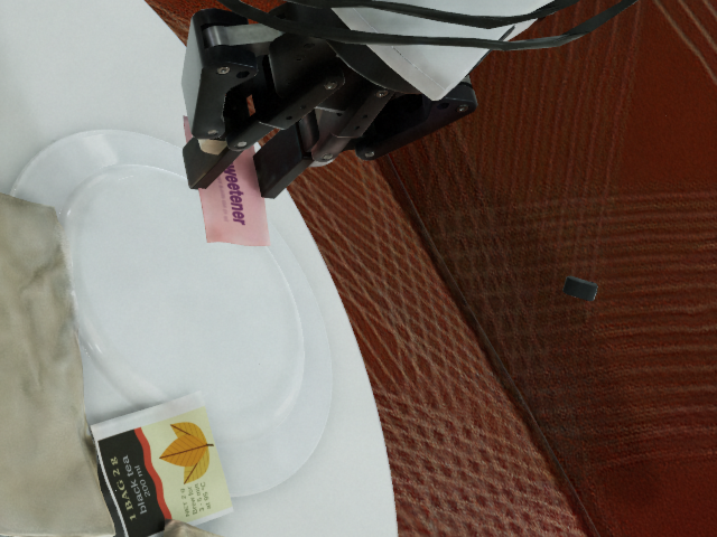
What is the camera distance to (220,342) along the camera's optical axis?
1.131 m

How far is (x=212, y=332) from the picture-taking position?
1.130m

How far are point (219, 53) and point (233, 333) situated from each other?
20.3 cm

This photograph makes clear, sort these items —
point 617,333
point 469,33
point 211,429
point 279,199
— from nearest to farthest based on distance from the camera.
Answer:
point 469,33
point 211,429
point 279,199
point 617,333

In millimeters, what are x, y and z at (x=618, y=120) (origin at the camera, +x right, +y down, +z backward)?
(180, -103, -1701)

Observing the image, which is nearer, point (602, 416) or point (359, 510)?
point (359, 510)

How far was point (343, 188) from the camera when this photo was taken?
173.5 centimetres

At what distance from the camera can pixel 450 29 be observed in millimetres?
887

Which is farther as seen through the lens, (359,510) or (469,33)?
(359,510)

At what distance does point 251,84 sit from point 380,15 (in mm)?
166

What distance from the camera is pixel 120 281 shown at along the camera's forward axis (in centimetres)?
110.6

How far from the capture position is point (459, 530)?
163.3cm

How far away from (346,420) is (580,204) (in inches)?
22.50

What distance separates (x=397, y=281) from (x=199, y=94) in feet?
2.438

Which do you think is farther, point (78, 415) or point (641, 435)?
point (641, 435)

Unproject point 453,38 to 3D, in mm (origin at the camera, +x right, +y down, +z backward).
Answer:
(32, -79, -838)

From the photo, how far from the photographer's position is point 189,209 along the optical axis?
1161mm

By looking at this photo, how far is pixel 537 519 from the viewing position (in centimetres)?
169.6

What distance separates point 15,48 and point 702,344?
68.4cm

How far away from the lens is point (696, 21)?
165.8 centimetres

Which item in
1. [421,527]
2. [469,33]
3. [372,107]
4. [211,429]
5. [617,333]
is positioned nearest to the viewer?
[469,33]

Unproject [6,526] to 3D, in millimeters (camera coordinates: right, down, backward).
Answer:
(-145, 106, -1010)

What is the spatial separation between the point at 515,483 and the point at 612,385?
4.05 inches
